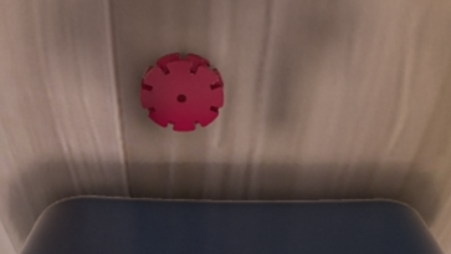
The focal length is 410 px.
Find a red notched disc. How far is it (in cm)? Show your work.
Position in the image: (195, 87)
Endpoints: (140, 95), (223, 95)
Apparent span = 223 - 140 = 83 px
True span: about 3.2 cm
Depth = focal length * true span / apparent span = 410 * 3.2 / 83 = 15.8 cm
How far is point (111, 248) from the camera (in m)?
0.158
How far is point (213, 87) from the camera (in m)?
0.156
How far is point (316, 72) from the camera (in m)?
0.158
